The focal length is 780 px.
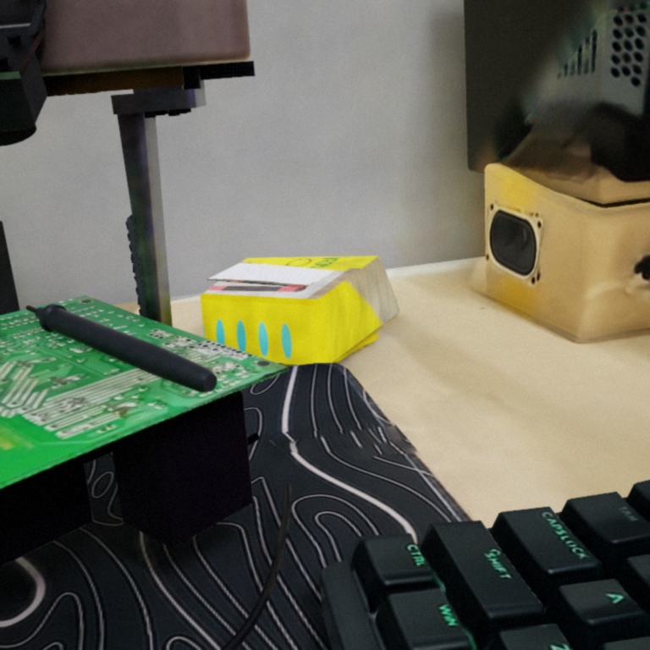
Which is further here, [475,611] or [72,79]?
[72,79]

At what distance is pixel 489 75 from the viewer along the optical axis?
0.524 m

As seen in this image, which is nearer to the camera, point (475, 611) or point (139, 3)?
point (475, 611)

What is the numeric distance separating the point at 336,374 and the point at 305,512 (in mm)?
134

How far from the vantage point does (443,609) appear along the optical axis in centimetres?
17.6

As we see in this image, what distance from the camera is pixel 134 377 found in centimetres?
22.3

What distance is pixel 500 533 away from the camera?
8.12 inches

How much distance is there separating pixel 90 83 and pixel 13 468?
13.5 centimetres

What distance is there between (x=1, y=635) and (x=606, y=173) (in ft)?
1.176

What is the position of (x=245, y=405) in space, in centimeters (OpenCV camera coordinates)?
(-3.7, 3.8, 36.5)

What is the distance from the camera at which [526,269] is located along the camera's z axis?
19.25 inches

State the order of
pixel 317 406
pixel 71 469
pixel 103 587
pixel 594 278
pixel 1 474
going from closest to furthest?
pixel 1 474, pixel 71 469, pixel 103 587, pixel 317 406, pixel 594 278

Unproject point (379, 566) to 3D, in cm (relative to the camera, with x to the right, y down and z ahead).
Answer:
(1.3, 5.9, 19.1)

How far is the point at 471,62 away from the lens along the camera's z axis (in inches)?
21.52

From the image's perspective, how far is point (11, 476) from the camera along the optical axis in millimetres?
172

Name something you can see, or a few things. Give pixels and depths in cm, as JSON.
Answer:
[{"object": "yellow carton", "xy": [282, 321], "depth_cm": 40.8}, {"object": "black cord", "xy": [240, 636], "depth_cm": 17.7}]

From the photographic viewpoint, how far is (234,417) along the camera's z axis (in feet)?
0.757

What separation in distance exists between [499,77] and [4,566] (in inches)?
16.41
